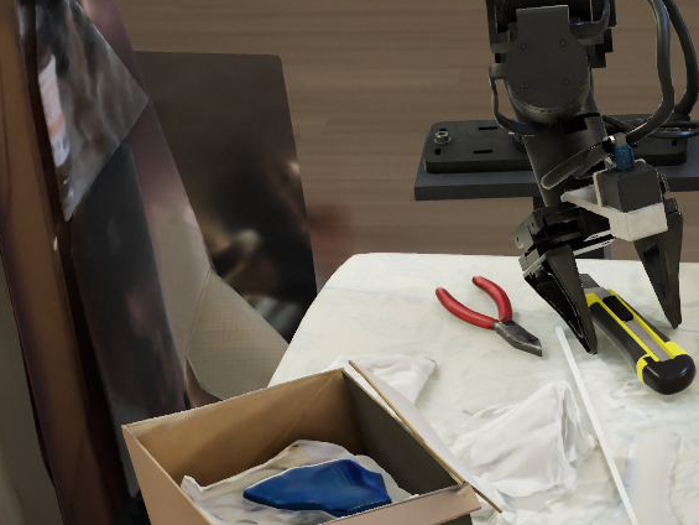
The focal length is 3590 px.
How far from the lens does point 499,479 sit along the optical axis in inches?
92.23

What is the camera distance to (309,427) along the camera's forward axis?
7.558ft

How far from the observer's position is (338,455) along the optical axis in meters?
2.28

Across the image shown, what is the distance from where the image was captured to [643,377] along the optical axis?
2.43 metres

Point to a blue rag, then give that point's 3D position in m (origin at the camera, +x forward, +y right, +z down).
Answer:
(344, 476), at (2.242, -0.003, 0.133)

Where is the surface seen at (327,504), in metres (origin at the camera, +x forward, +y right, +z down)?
(2.220, -0.014, 0.149)

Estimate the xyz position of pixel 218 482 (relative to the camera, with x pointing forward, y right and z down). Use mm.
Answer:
(2268, -83, 139)

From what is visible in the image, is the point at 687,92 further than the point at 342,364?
Yes

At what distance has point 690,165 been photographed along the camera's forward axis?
269.1 centimetres

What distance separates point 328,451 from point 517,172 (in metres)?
0.49

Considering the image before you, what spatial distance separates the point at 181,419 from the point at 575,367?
330 mm

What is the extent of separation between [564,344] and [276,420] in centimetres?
28.3

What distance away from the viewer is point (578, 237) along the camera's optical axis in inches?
98.89

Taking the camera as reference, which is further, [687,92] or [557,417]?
[687,92]

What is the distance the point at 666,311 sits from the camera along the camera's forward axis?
2.51 m

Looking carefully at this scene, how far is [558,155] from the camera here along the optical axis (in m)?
2.48

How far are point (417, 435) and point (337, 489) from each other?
63 millimetres

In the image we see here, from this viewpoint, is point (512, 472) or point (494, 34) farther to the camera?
point (494, 34)
